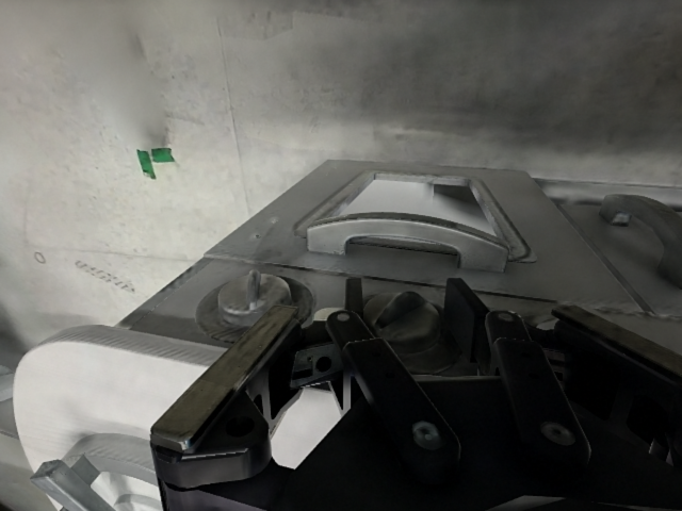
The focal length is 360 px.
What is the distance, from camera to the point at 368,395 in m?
0.09

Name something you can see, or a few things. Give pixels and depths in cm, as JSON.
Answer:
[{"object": "oven door", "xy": [419, 218], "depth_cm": 21.6}]

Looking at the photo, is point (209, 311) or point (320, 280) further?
point (320, 280)

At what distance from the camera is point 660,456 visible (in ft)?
0.28

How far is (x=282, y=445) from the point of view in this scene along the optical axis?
15.2 cm

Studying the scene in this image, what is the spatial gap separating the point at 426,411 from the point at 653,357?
0.07m

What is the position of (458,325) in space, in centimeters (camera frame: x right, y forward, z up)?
(5.0, 15.1, -2.9)

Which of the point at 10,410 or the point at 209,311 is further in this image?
the point at 10,410

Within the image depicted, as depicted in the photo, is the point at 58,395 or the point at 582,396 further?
the point at 58,395

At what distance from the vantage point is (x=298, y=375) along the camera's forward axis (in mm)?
119

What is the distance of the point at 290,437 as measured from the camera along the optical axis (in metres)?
0.15

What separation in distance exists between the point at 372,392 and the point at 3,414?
1208 millimetres

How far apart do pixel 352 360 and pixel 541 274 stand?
16.8 centimetres

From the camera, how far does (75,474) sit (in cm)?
17.1

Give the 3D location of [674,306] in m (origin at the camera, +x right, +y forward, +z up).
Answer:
(0.173, 0.187, -0.026)

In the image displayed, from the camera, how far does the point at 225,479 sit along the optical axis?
73mm

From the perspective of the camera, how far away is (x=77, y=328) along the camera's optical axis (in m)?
0.17

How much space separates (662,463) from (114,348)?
0.585 feet
